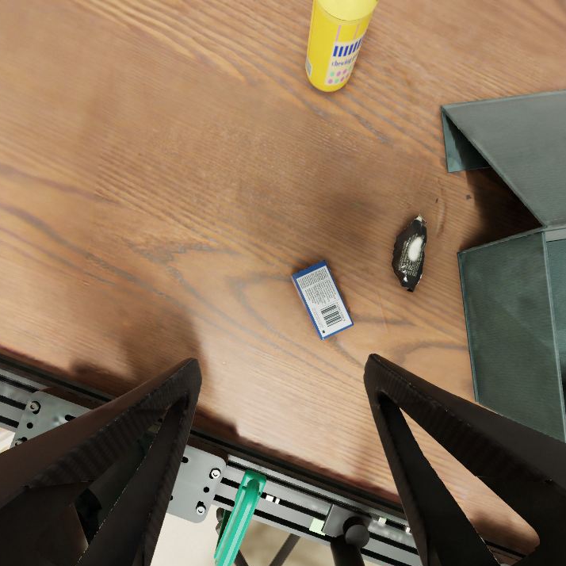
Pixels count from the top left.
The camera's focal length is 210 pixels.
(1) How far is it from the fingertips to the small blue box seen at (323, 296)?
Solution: About 13.6 centimetres.
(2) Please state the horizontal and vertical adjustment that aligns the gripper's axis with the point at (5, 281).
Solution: 30.3 centimetres left, 1.5 centimetres down.
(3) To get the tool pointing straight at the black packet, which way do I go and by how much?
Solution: 13.9 centimetres right, 0.6 centimetres up.
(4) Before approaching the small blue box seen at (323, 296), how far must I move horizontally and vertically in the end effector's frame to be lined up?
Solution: 4.5 centimetres right, 2.4 centimetres down.
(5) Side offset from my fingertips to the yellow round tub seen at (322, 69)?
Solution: 4.4 centimetres right.
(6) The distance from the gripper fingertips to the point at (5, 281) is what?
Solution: About 33.7 centimetres.
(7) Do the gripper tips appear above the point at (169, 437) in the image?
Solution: Yes.
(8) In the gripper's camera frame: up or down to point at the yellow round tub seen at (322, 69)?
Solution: Up.
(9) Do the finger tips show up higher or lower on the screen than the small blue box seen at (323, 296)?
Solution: Lower.
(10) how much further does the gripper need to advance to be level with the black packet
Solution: About 15.2 centimetres.
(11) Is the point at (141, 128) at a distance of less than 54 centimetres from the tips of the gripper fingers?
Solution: Yes.
